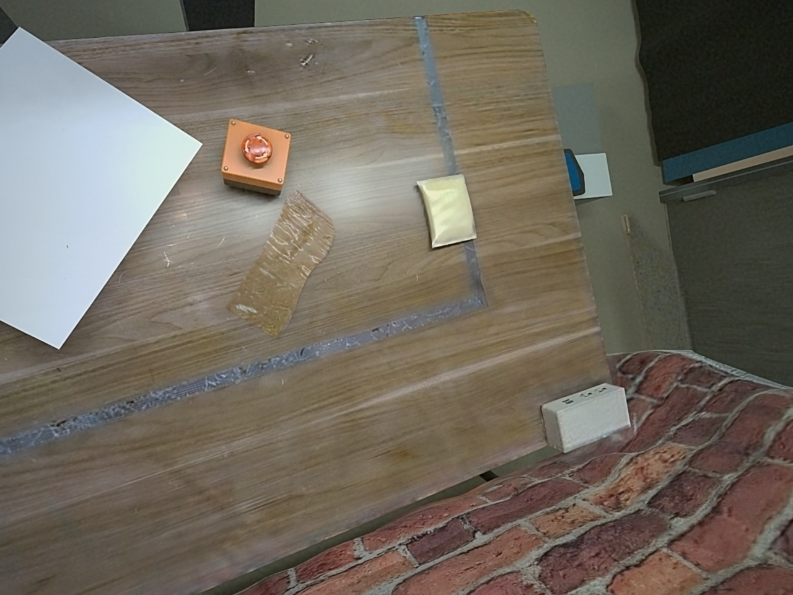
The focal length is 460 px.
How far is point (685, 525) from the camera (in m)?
0.547
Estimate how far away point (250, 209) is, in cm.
64.7
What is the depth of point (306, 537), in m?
0.665
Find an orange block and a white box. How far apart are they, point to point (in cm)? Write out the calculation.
Orange block: pixel (261, 168), depth ≈ 58.9 cm
White box: pixel (562, 431), depth ≈ 74.4 cm
Difference in the image plane ≈ 58.0 cm
Depth difference = 74.4 − 58.9 = 15.5 cm
Straight-line distance = √(difference in the image plane² + depth difference²) = √(58.0² + 15.5²) = 60.0 cm
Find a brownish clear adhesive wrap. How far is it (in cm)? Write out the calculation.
Pixel: (304, 245)
Edge pixels: (252, 324), (317, 207)
Size in the image = √((317 − 252)² + (324 − 207)²) = 134 px
Real size ≈ 19.1 cm
Distance = focal length × real size / size in the image = 460 × 19.1 / 134 = 65.6 cm
